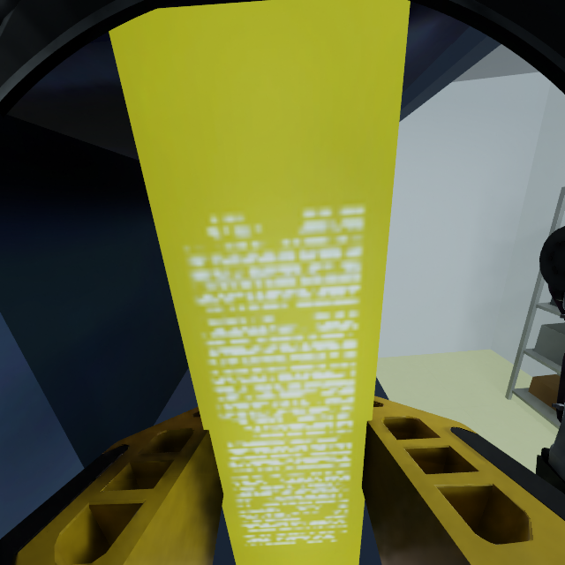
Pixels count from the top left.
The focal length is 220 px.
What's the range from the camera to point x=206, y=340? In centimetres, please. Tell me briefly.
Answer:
The distance from the camera to point x=206, y=340 is 5.6 cm.
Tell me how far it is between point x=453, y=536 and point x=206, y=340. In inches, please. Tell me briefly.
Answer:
A string stretched from point x=453, y=536 to point x=206, y=340 would measure 2.2 in.
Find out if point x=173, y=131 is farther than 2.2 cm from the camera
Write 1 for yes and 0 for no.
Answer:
1
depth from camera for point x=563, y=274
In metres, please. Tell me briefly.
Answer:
The distance from the camera to point x=563, y=274 is 0.215 m.
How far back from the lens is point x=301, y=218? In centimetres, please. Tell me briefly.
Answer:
Point x=301, y=218 has a depth from the camera of 4.7 cm.
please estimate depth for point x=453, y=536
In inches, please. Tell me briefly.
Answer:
The depth of point x=453, y=536 is 1.3 in.
